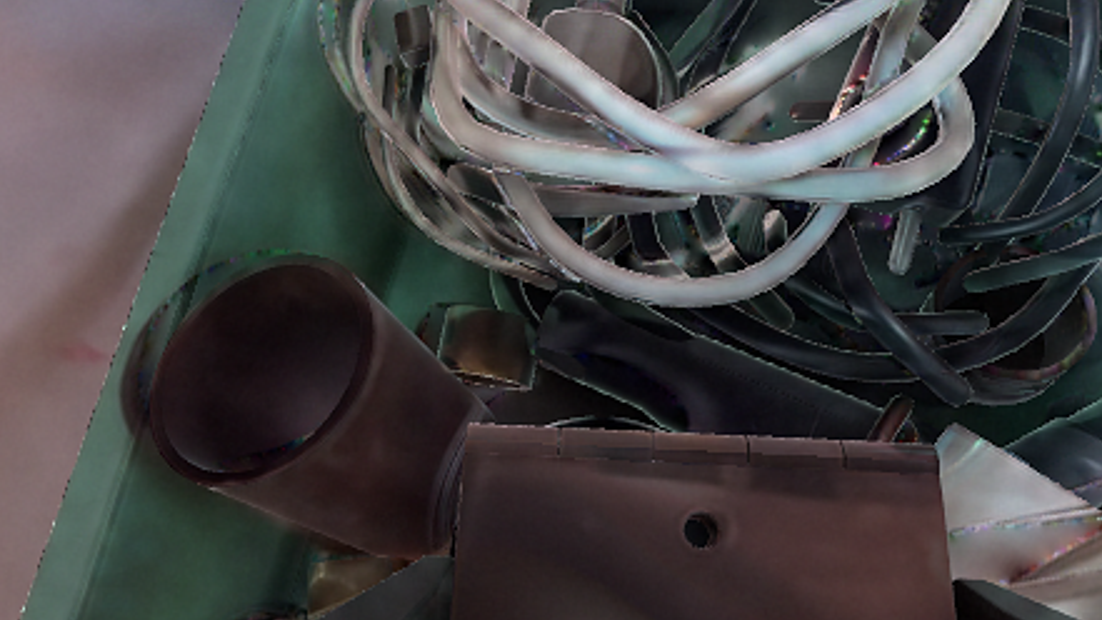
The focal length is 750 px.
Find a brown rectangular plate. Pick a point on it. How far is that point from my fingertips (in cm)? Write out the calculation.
Where the fingertips would meet: at (682, 603), depth ≈ 10.5 cm
Brown rectangular plate: at (608, 616), depth ≈ 10.0 cm
Ahead = object depth - fingertip depth = 10.0 - 10.5 = -0.5 cm
Right of the fingertips ≈ -1.0 cm
Down from the fingertips ≈ 0.0 cm
Total distance = √(ahead² + right² + down²) = √((-0.5)² + (-1.0)² + 0.0²) = 1.1 cm
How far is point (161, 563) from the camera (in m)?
0.160
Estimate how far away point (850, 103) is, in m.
0.164
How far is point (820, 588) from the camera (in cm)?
10.1
